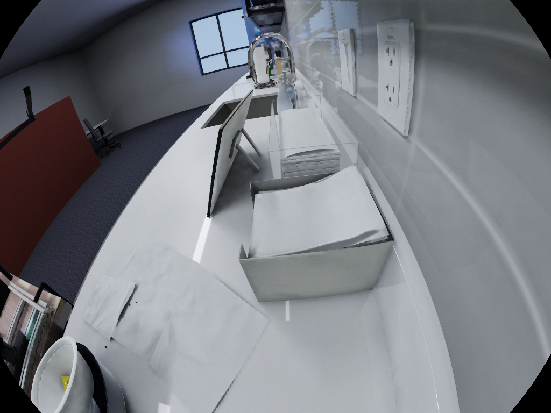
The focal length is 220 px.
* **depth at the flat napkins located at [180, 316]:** 27.8 cm
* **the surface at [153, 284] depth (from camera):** 32.6 cm
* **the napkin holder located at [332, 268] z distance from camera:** 22.9 cm
